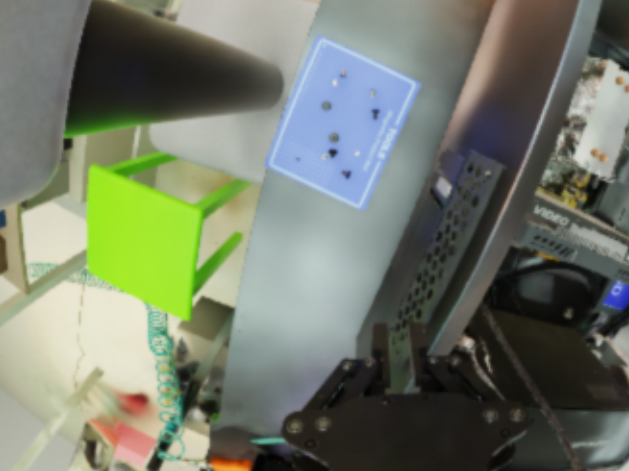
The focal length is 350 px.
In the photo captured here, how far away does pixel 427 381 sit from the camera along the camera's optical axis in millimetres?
136

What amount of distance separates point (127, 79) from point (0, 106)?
5.48 inches

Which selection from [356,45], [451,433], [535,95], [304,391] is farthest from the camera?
[304,391]

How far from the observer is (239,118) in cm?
80.5

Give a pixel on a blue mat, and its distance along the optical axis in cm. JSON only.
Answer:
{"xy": [308, 129], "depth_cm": 33.2}

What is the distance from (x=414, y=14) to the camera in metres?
0.28

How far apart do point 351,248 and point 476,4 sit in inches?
11.34

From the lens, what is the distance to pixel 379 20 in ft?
0.93

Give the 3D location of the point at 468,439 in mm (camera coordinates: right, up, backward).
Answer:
(49, -72, -98)

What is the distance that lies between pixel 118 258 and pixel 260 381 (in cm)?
56.1

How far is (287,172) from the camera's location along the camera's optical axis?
13.81 inches

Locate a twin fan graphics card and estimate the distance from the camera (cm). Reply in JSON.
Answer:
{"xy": [603, 248], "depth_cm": 20.4}

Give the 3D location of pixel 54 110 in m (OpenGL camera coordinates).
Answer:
(-0.170, 0.071, -0.172)

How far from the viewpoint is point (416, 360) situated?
0.14m

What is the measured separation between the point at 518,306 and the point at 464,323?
0.23 meters

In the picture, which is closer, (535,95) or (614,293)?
(535,95)

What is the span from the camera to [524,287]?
0.34m

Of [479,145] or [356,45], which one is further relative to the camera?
[356,45]

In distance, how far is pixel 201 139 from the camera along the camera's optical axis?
2.751 feet
